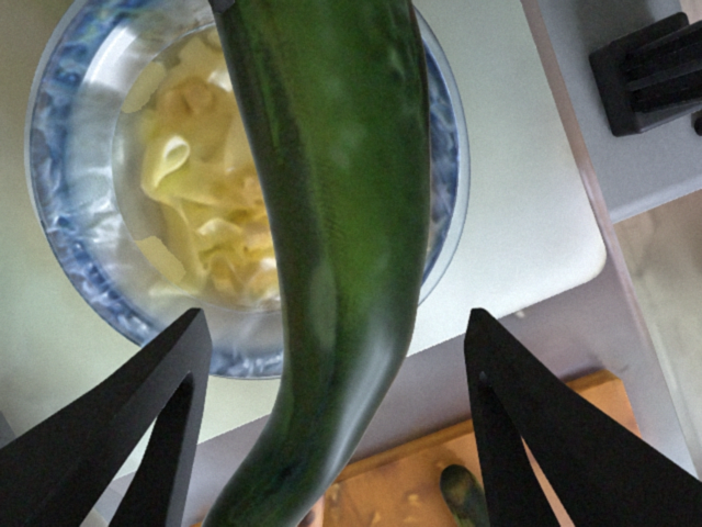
Could you estimate how far the point at (x=189, y=382) is from the camera? I need it in millimeters.
=> 109
What's the z-distance of the green cucumber @ (x=326, y=206) from the camera? I need it in millimeters.
=> 124
i need the depth for the point at (x=287, y=306)
I need it in millimeters.
=> 137
Of the point at (x=613, y=153) and the point at (x=258, y=34), which sits deeper in the scene?
=> point at (x=613, y=153)
Is it the point at (x=274, y=436) or the point at (x=115, y=408) that's farther from the camera?
=> point at (x=274, y=436)
